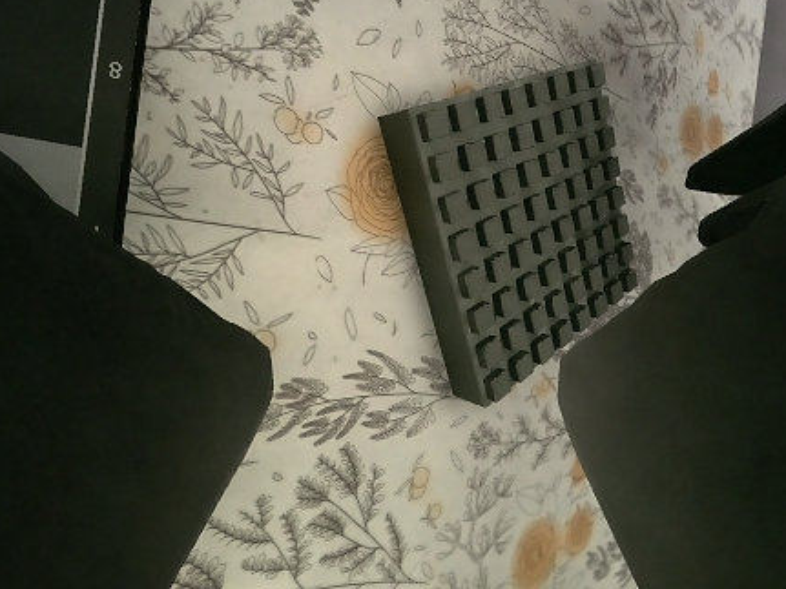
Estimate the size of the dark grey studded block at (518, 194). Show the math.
True span ≈ 12.6 cm
Endpoints: (489, 87), (560, 347)
Span in the image = √((560 − 489)² + (347 − 87)²) = 270 px
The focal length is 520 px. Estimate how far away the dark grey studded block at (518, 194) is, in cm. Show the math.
Distance from the camera = focal length × true span ÷ span in the image = 520 × 12.6 ÷ 270 = 24.3 cm
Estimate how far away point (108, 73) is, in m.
0.112
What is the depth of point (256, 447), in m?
0.179
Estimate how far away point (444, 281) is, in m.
0.211
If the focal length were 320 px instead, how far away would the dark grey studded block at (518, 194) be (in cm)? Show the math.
Distance from the camera = focal length × true span ÷ span in the image = 320 × 12.6 ÷ 270 = 14.9 cm
